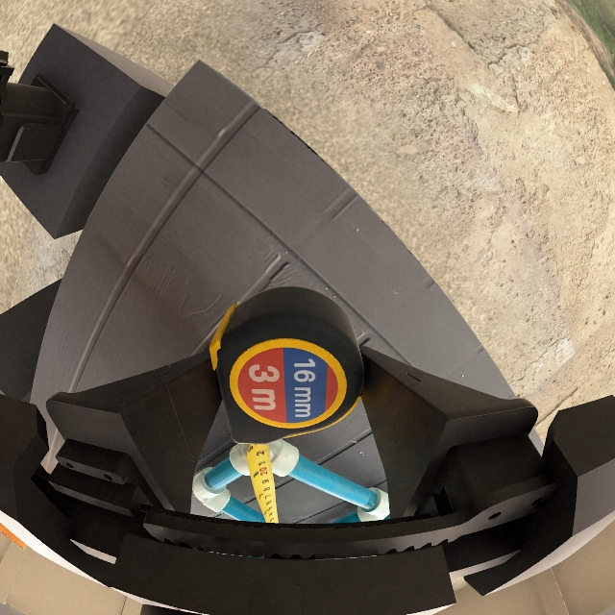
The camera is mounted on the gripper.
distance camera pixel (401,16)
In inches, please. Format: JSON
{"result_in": 22.4}
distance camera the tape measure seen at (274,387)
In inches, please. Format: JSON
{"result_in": 4.1}
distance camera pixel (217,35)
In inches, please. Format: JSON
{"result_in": 24.1}
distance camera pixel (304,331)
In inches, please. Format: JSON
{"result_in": 3.8}
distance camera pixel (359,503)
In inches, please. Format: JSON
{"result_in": 10.3}
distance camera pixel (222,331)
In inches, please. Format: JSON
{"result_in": 4.0}
